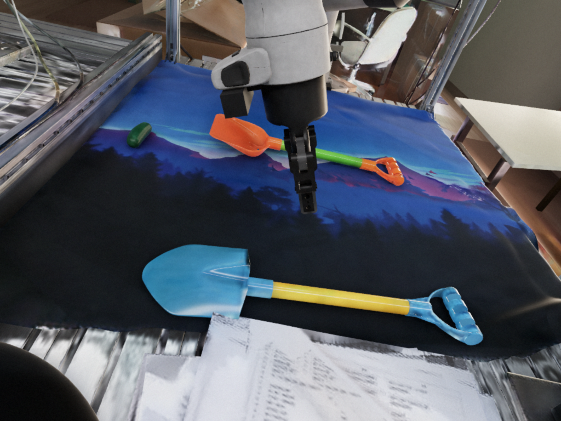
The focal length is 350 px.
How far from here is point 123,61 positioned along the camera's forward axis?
73.9 cm

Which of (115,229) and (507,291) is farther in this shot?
(507,291)

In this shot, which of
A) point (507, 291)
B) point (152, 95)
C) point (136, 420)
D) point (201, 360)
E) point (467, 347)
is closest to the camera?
point (136, 420)

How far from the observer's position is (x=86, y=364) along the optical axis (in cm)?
33.0

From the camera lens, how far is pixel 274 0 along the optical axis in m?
0.328

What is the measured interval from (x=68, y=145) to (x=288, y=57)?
1.302ft

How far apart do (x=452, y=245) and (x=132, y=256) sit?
1.623ft

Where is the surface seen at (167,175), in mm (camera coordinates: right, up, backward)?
(-185, 58, -580)

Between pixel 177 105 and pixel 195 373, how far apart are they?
0.615 m

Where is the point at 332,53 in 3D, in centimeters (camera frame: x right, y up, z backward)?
(5.7, 17.2, -38.8)

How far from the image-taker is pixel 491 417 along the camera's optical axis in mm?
367

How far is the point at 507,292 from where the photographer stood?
0.526 metres

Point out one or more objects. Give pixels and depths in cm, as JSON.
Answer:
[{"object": "green cucumber", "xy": [136, 139], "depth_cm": 60.9}, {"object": "blue-yellow shovel", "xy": [212, 274], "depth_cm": 41.1}, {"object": "orange-green shovel", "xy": [247, 134], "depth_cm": 71.4}]

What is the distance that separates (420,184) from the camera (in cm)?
73.0

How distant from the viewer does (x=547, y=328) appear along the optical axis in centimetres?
47.8

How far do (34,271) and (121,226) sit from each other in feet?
0.361

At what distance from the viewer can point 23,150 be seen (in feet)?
1.457

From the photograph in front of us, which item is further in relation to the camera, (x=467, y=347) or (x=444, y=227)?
(x=444, y=227)
